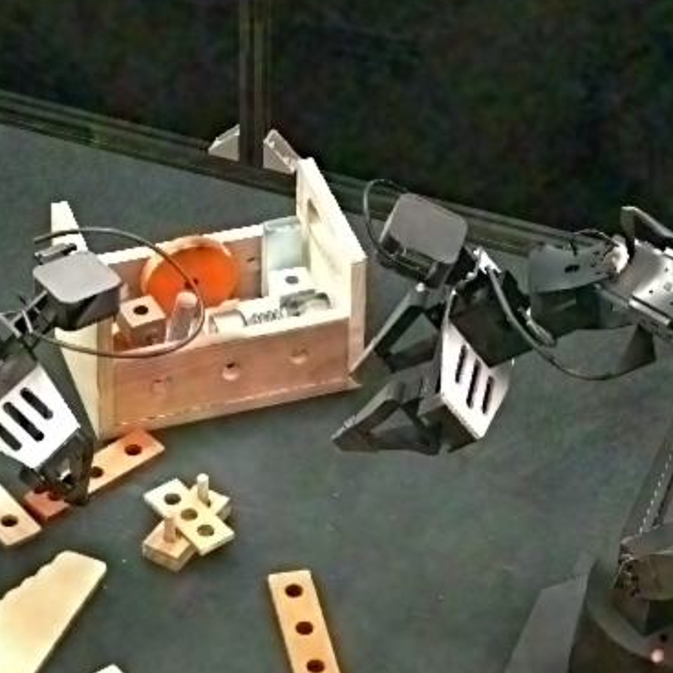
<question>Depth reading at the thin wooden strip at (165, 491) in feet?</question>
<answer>approx. 6.5ft</answer>
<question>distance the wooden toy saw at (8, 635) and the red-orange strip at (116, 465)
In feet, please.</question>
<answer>approx. 0.6ft</answer>
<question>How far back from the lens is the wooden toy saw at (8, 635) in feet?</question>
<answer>approx. 6.2ft</answer>
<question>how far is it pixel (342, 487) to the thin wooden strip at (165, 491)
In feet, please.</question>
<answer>approx. 0.4ft</answer>
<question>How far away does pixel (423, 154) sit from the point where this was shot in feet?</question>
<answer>approx. 7.3ft</answer>
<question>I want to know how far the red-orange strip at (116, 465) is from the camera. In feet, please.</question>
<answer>approx. 6.6ft</answer>
